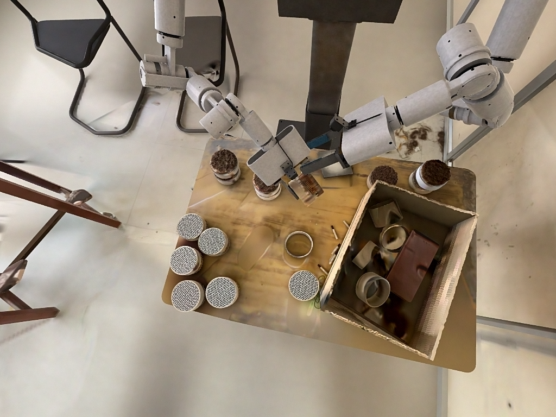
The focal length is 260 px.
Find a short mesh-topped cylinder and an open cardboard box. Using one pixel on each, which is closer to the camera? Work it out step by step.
Short mesh-topped cylinder: pixel (219, 241), depth ≈ 90.0 cm
Open cardboard box: pixel (448, 263), depth ≈ 77.2 cm
Comparison: 77.2 < 90.0
Answer: open cardboard box
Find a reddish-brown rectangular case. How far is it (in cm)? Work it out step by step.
Position in the image: (415, 255)
Opposite edges: (395, 294), (425, 236)
Apparent size = √((425 - 395)² + (294 - 236)²) = 65 px
True size ≈ 20.2 cm
Depth = focal length · true size / apparent size = 260 · 20.2 / 65 = 80.8 cm
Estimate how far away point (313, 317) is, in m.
0.872
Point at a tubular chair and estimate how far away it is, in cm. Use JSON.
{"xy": [88, 48], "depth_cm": 177.8}
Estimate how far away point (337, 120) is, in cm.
52.2
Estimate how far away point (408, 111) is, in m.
0.467
